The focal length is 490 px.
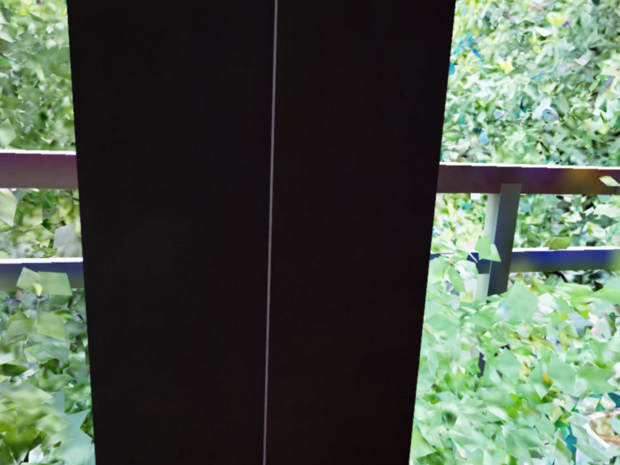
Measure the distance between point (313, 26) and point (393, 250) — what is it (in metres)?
0.07

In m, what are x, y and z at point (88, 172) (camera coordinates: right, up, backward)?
(-0.060, 0.016, -0.133)

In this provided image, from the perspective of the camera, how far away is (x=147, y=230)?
0.458 ft

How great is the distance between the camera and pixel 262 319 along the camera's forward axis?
154 millimetres

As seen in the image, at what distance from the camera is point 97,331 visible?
143 millimetres

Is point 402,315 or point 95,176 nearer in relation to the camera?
point 95,176

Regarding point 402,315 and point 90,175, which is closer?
point 90,175

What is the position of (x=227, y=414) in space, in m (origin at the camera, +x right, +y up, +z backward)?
(-0.027, -0.059, -0.159)

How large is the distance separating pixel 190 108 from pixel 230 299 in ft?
0.19

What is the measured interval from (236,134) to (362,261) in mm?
55

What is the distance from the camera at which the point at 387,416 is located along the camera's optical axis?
0.17 meters

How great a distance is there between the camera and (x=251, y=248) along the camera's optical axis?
148 mm

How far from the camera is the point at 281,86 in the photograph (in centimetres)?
13.5

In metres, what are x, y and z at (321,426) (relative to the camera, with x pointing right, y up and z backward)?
(0.004, -0.065, -0.163)

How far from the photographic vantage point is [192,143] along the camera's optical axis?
0.450 feet

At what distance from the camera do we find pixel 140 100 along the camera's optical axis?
0.431ft

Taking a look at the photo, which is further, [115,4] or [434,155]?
[434,155]

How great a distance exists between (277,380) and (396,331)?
4.2 centimetres

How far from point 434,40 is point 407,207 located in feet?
0.16

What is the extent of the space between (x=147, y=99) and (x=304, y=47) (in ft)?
0.15

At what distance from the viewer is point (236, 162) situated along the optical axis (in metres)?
0.14
